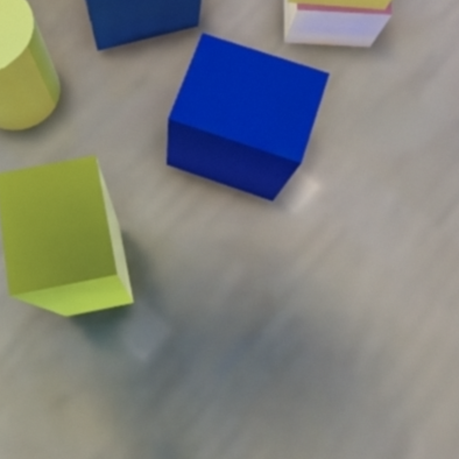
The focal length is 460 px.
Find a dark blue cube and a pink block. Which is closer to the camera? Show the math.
Dark blue cube: pixel (269, 111), depth: about 11.8 cm
Pink block: pixel (355, 28), depth: about 14.9 cm
Compare the depths: 11.8 < 14.9
Closer to the camera: dark blue cube
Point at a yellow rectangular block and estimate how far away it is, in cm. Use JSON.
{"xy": [64, 213], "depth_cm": 8.7}
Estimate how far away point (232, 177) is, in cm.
13.7
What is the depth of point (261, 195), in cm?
14.2
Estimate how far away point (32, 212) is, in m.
0.087
